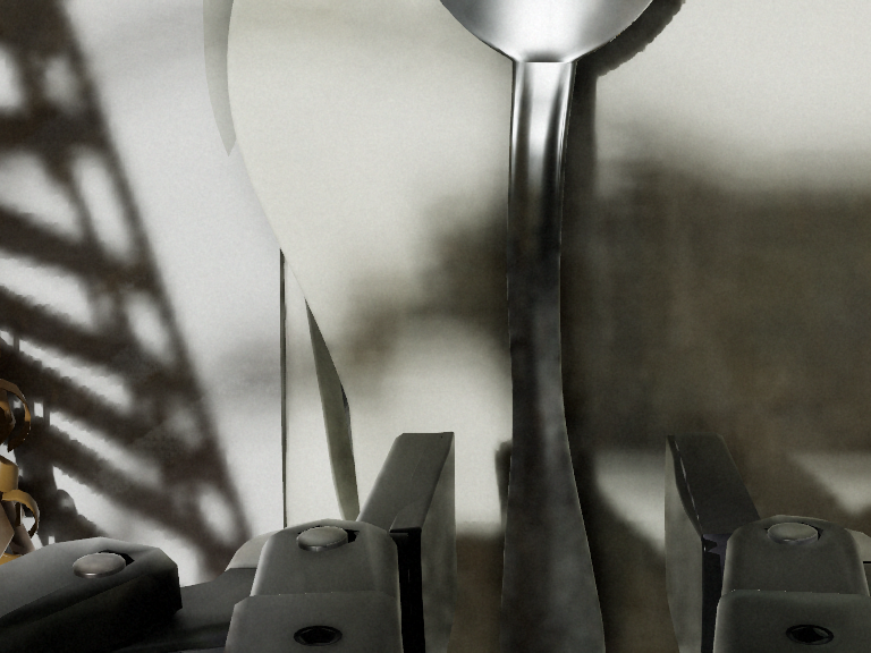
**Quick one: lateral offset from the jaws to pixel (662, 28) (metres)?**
Right by 0.013 m.

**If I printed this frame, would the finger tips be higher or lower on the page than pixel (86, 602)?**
Higher.

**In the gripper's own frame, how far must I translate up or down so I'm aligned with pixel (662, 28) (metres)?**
Up by 0.058 m.

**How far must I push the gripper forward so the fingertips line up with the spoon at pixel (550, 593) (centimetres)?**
Approximately 2.6 cm.

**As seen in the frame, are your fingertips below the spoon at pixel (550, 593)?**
No.

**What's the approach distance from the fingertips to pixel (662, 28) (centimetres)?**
Approximately 1.2 cm.

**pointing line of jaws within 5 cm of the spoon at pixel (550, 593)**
Yes.

